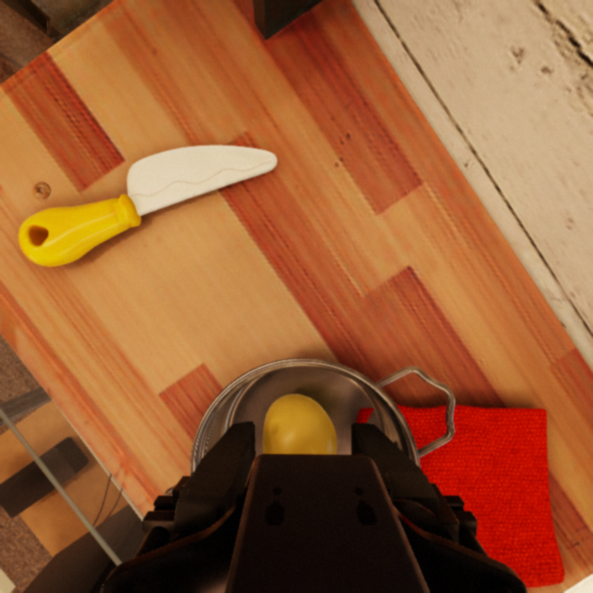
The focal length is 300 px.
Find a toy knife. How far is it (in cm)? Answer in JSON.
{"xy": [70, 224], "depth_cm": 13.9}
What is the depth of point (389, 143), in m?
0.15
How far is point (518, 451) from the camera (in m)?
0.15
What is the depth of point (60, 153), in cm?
15.0
